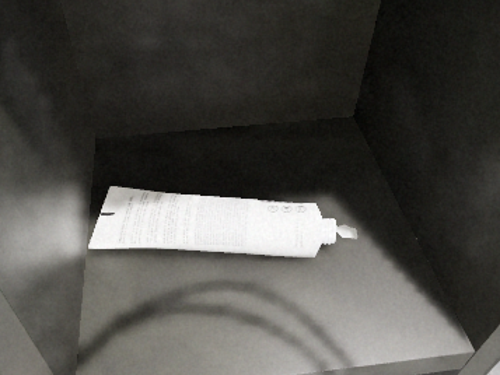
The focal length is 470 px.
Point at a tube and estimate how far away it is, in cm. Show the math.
Location: (144, 224)
Opposite edges: (99, 217), (336, 226)
Size in the image = √((336 - 99)² + (226 - 217)²) = 237 px
Actual size ≈ 13.5 cm
Distance from the camera = focal length × actual size / size in the image = 470 × 13.5 / 237 = 26.8 cm
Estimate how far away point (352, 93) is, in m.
0.341
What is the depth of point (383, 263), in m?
0.265
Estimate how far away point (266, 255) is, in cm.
27.0
